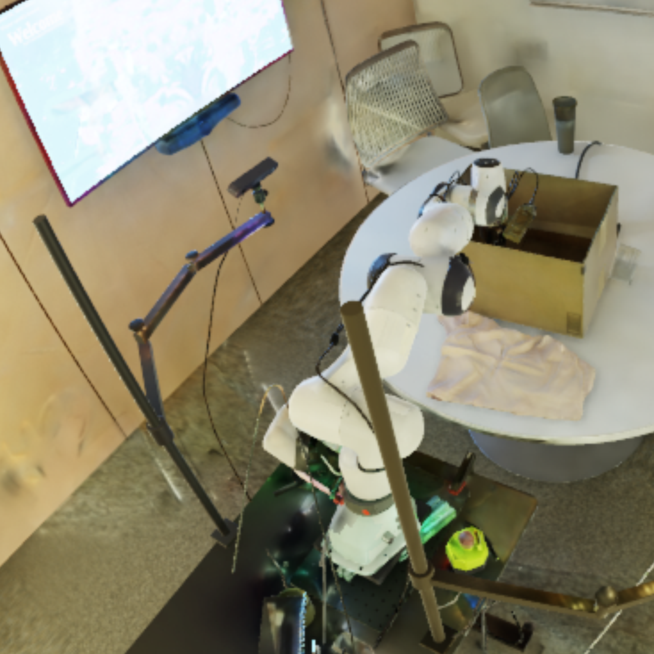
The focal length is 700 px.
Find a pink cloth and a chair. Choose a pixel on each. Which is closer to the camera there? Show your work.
Pink cloth: at (514, 357), depth ~ 179.0 cm
Chair: at (396, 91), depth ~ 320.3 cm
Depths: 179.0 < 320.3
Closer: pink cloth
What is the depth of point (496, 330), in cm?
184.8
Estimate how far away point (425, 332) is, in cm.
194.6
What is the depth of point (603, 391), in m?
1.669
